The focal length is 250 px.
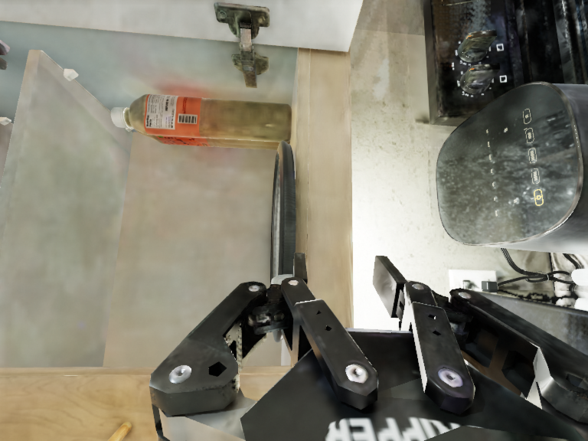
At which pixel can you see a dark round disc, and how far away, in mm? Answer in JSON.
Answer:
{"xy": [285, 243], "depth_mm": 243}

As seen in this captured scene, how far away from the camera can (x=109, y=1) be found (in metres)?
0.273

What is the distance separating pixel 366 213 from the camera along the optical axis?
583mm

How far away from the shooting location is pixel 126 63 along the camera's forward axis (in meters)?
0.366

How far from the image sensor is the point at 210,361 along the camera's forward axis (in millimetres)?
73

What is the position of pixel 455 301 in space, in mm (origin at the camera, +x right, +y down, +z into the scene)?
(72, 36, 111)

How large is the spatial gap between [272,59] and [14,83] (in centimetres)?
44.4

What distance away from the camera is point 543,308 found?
356 millimetres

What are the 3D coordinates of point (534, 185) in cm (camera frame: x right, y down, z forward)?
(35.7, -5.2, 36.7)

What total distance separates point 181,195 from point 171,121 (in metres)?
0.206

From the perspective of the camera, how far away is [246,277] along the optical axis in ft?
1.770

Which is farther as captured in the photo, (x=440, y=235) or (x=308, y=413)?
(x=440, y=235)

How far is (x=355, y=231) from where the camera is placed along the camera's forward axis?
0.575 metres

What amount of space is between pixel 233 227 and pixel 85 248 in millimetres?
264

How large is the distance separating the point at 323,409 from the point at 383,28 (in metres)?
0.853

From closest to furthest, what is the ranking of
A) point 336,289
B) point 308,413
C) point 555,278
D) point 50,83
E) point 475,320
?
1. point 308,413
2. point 475,320
3. point 336,289
4. point 50,83
5. point 555,278

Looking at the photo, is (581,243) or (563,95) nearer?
(563,95)

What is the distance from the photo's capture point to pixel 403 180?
603 mm
